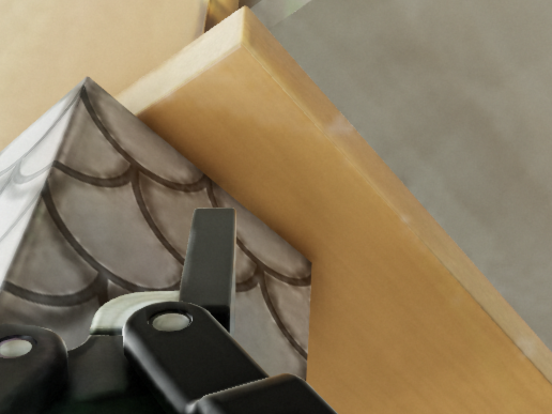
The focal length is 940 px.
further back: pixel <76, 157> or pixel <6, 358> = pixel <76, 157>
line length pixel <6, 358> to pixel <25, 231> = 136 millimetres
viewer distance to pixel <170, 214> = 292 millimetres
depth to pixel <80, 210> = 260 millimetres
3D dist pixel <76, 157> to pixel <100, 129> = 19 millimetres
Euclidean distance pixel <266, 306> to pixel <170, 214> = 45 millimetres
